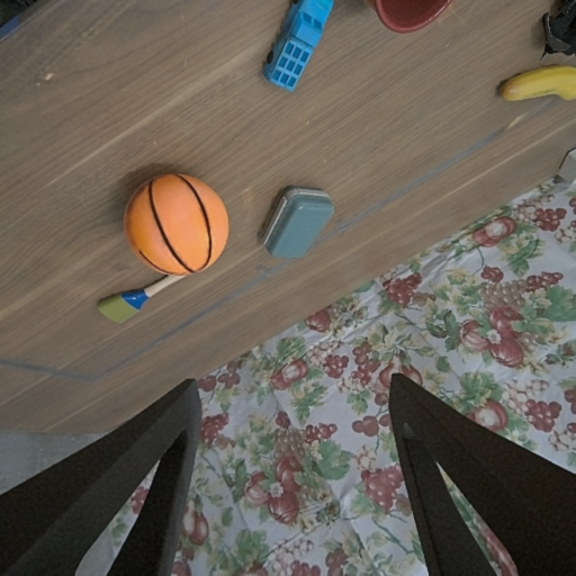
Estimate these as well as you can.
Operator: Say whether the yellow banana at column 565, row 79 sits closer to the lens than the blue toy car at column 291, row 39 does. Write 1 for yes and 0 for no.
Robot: 0
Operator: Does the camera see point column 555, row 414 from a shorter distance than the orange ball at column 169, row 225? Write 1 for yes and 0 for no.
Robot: 0
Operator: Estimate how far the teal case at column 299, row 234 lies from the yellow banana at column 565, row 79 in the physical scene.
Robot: roughly 45.7 cm
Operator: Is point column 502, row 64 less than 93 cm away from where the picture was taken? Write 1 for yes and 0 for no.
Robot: 1
